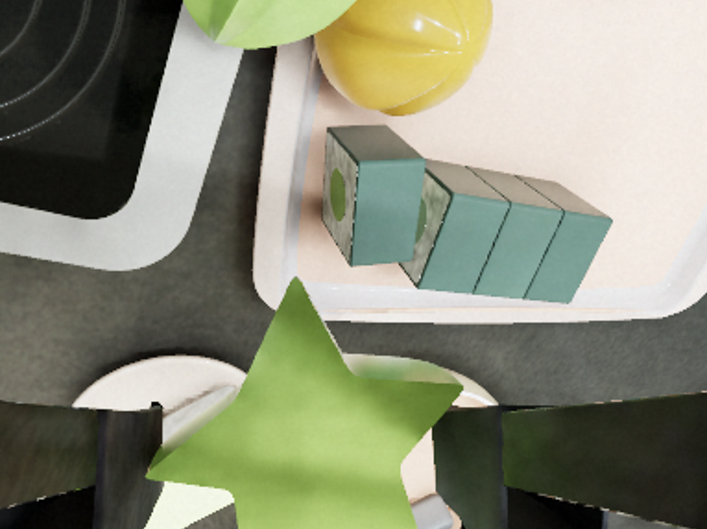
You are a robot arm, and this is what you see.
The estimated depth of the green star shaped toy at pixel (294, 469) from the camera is 88 mm.
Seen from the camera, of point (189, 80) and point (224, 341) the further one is point (224, 341).
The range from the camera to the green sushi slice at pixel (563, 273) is 230 mm.
